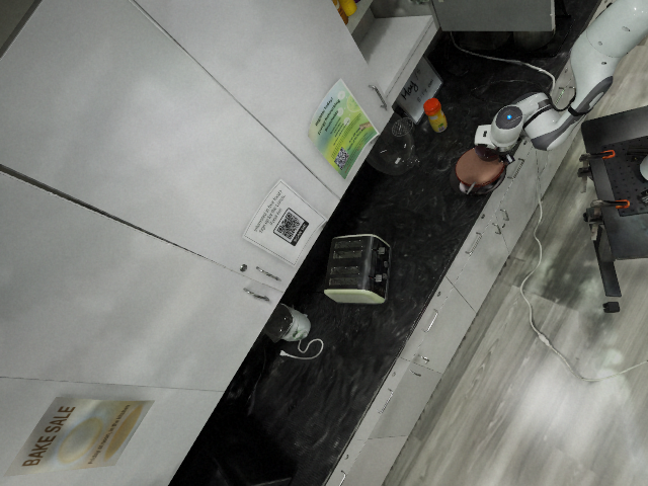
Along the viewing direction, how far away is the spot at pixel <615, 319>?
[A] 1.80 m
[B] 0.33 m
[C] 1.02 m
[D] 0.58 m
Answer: [A] 1.80 m
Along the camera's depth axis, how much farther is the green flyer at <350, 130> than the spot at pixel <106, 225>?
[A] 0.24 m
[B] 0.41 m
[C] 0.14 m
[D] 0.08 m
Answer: [B] 0.41 m
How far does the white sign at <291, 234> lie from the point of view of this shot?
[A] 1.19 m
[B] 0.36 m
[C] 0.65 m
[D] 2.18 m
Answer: [A] 1.19 m
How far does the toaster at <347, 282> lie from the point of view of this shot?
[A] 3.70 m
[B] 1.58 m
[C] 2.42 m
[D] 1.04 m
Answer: [B] 1.58 m
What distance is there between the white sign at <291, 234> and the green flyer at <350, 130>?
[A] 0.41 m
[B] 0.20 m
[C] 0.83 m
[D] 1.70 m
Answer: [A] 0.41 m
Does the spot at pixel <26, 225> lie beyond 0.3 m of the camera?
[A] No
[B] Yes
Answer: [B] Yes
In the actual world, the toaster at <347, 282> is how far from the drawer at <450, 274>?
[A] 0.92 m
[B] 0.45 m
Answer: [B] 0.45 m
